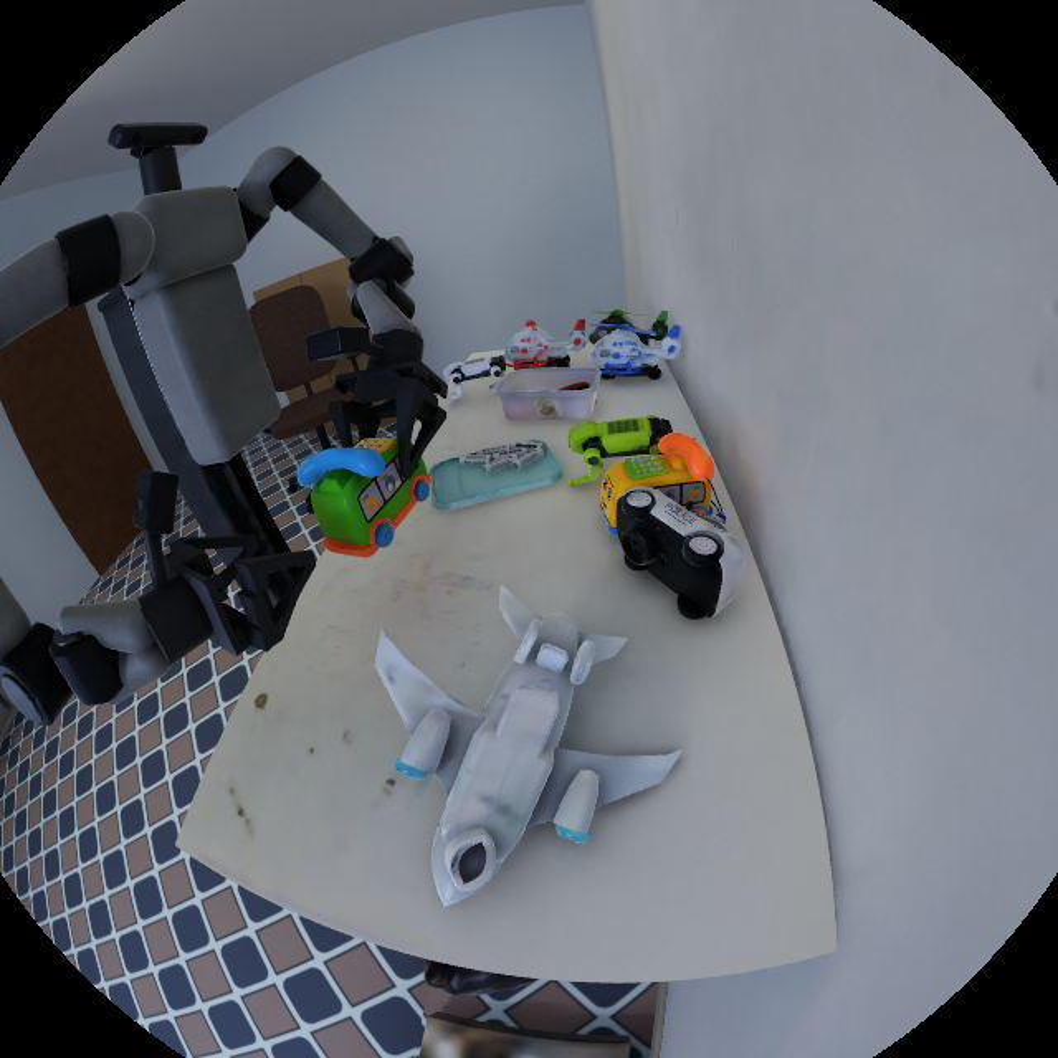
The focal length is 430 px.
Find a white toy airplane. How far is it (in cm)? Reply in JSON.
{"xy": [519, 741], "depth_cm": 24.0}
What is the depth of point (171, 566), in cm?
25.7
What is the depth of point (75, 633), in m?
0.174
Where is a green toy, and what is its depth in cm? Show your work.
Position in the image: (624, 432)
Edge pixels: (579, 454), (669, 421)
Apparent size = √((669 − 579)² + (454 − 421)²) = 96 px
Actual size ≈ 11.9 cm
Depth = focal length × actual size ÷ apparent size = 430 × 11.9 ÷ 96 = 53.3 cm
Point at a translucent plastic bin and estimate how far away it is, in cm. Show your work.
Position in the image: (538, 399)
Edge pixels: (494, 393), (596, 393)
Apparent size = 596 − 494 = 102 px
Actual size ≈ 17.1 cm
Depth = focal length × actual size ÷ apparent size = 430 × 17.1 ÷ 102 = 72.1 cm
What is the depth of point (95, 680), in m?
0.180
